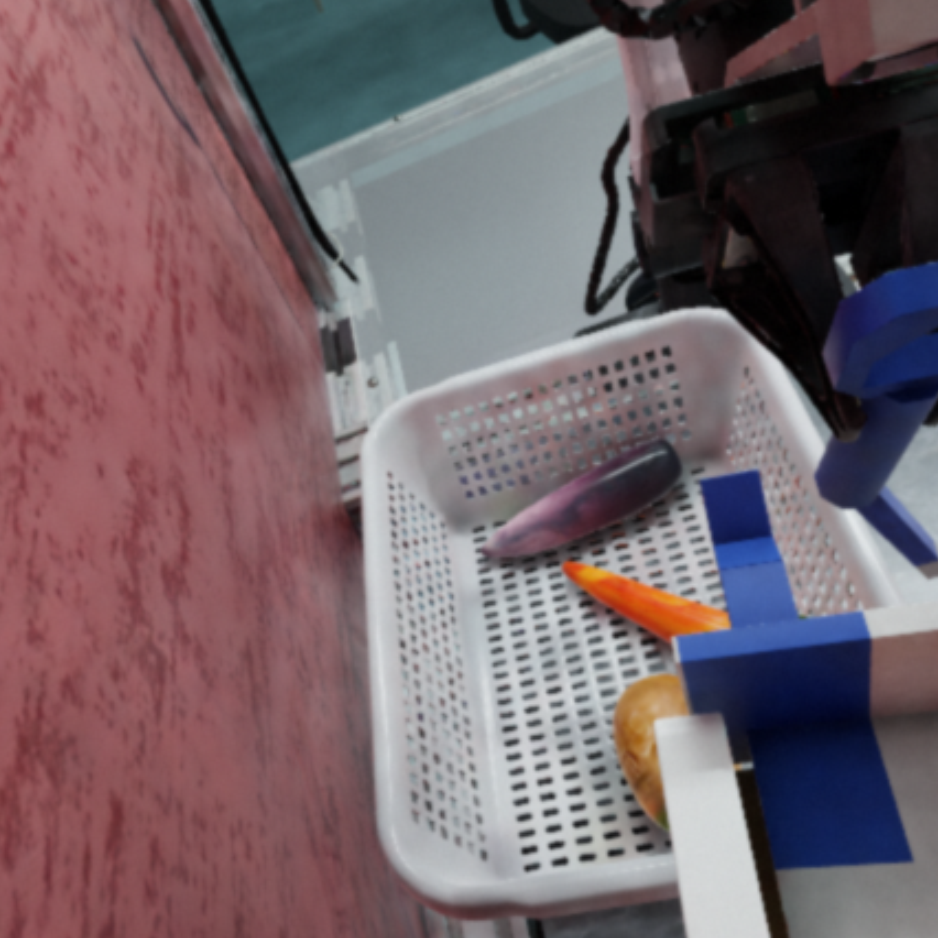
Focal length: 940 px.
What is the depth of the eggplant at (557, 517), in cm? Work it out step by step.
True size ≈ 14.5 cm
Edges: (484, 554), (678, 458)
Apparent size = √((678 − 484)² + (554 − 458)²) = 216 px
Distance = focal length × true size / apparent size = 940 × 14.5 / 216 = 63.1 cm
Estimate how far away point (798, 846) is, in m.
0.17
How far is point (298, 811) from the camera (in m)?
0.44
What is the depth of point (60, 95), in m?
0.47
